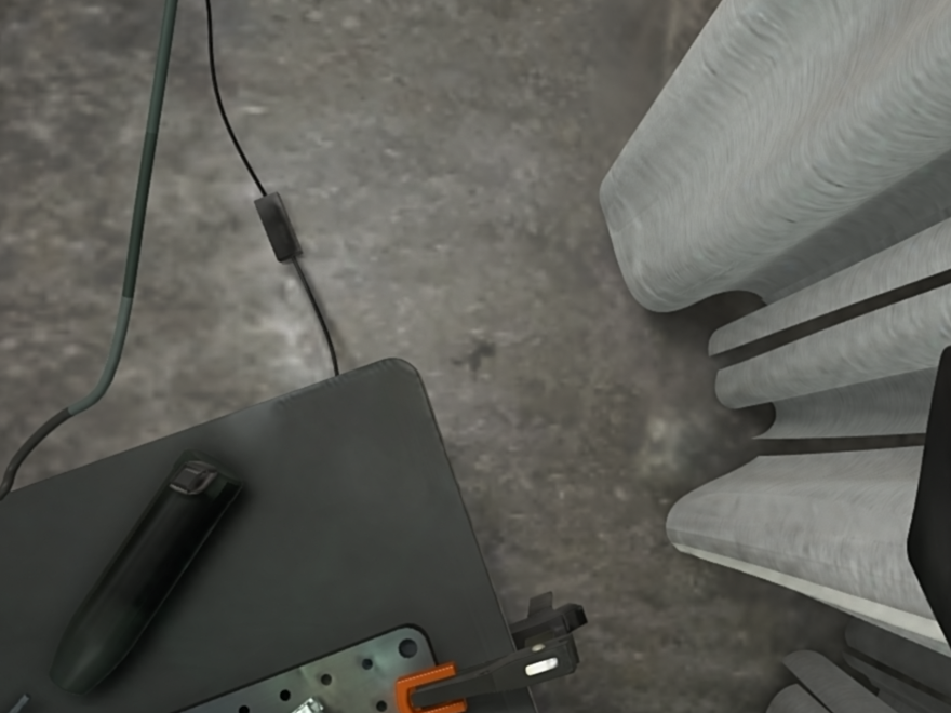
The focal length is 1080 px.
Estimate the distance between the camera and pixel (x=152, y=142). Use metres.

0.368

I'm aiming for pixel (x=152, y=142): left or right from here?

left

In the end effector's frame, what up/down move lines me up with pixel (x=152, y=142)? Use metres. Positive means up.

-0.053

